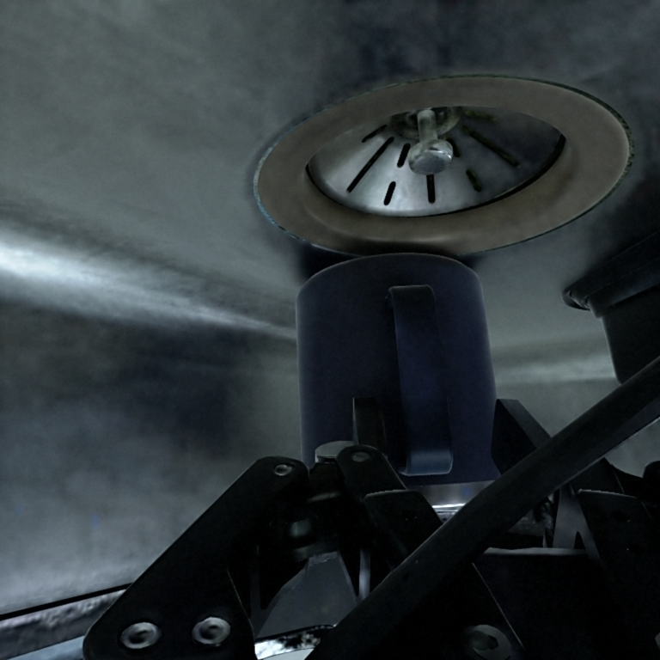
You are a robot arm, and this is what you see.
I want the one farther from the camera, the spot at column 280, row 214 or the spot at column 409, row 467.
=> spot at column 280, row 214
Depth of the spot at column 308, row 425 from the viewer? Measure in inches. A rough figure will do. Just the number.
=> 8
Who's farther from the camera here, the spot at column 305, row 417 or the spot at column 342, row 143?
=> spot at column 305, row 417
